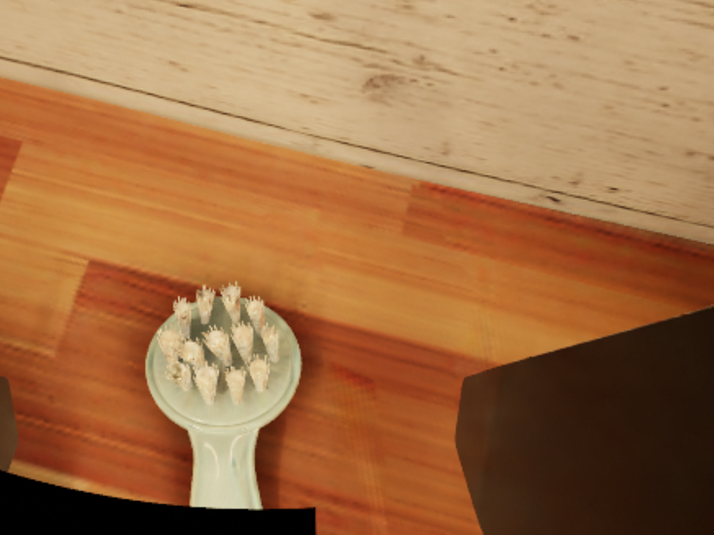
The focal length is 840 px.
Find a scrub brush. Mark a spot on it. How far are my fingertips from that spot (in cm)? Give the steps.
Where the fingertips would meet: at (235, 406), depth ≈ 11.7 cm
Scrub brush: at (236, 357), depth ≈ 21.9 cm
Ahead = object depth - fingertip depth = 21.9 - 11.7 = 10.2 cm
Right of the fingertips ≈ -0.3 cm
Down from the fingertips ≈ 0.9 cm
Total distance = √(ahead² + right² + down²) = √(10.2² + (-0.3)² + 0.9²) = 10.2 cm
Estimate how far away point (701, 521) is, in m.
0.057
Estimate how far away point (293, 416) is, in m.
0.228
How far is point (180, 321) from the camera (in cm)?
21.6
